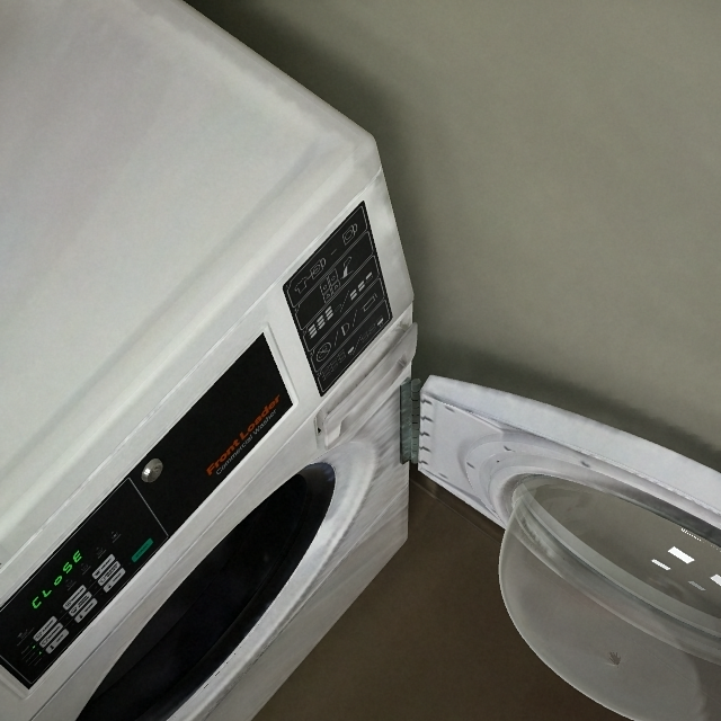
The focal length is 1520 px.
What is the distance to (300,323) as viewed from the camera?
1324mm

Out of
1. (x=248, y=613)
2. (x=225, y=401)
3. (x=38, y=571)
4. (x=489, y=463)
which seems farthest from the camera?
(x=248, y=613)

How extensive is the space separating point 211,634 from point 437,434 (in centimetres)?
40.6

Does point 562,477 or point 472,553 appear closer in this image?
point 562,477

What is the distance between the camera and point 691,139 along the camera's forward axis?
1168 millimetres

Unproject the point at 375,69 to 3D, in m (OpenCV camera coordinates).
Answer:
(0.014, -0.272, 1.416)

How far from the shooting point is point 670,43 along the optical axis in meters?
1.092

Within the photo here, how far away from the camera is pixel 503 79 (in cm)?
128.2

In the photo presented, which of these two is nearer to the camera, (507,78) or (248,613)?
(507,78)

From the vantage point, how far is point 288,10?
143.9 cm

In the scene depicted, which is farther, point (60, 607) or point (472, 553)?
point (472, 553)

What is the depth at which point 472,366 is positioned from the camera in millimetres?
1848

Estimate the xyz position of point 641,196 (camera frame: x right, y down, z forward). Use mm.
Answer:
(237, -138, 1282)

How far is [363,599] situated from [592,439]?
2.717 ft

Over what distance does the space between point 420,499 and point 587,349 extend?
2.609ft

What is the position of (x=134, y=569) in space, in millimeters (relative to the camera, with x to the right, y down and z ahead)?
(-198, 183, 1328)

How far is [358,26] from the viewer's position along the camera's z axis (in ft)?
4.507

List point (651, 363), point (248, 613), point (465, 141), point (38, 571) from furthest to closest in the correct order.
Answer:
point (248, 613) > point (651, 363) > point (465, 141) > point (38, 571)

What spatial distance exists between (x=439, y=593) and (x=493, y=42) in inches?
47.39

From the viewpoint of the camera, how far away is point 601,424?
154.6 centimetres

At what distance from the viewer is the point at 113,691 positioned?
1.844 meters

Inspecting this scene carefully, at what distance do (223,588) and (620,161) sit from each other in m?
0.883

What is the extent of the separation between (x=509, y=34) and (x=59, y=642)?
63.3 cm
